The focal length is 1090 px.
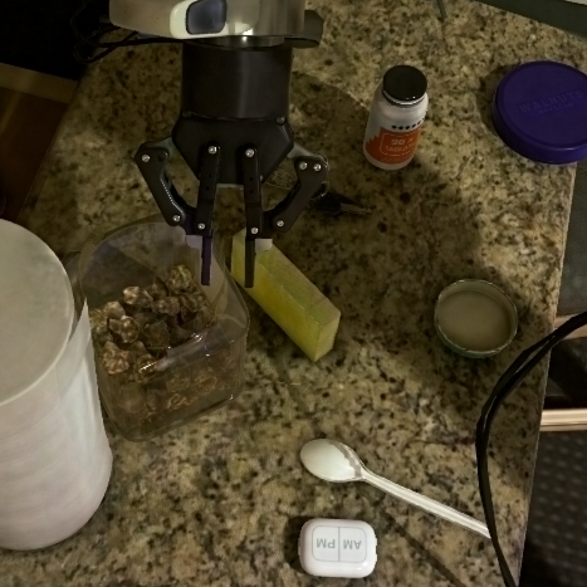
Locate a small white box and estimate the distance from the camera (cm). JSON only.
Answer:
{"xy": [357, 553], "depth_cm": 85.6}

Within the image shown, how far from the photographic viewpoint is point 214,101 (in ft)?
2.329

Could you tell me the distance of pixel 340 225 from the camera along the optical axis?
1.026 metres

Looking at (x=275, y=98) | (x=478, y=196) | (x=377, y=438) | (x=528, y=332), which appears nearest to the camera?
(x=275, y=98)

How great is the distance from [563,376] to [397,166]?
111.1 cm

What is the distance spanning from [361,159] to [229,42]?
382mm

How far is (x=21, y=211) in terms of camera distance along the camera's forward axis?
1.012 meters

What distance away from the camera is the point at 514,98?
3.564 ft

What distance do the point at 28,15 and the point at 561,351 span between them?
1.288 m

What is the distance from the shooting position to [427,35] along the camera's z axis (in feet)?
3.767

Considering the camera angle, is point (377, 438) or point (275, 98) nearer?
point (275, 98)

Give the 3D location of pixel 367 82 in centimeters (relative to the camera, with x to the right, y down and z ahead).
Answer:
(7.6, -21.6, 111.2)

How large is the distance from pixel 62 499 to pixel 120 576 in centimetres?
10.2

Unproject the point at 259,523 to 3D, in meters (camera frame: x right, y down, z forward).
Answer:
(-0.027, 0.185, 0.884)

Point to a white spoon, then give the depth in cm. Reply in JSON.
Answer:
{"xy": [329, 458], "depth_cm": 89.9}

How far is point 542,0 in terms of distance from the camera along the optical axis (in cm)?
54.1

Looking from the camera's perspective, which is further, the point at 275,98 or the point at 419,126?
the point at 419,126

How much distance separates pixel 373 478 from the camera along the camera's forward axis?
2.967 feet

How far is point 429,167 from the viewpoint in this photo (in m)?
1.066
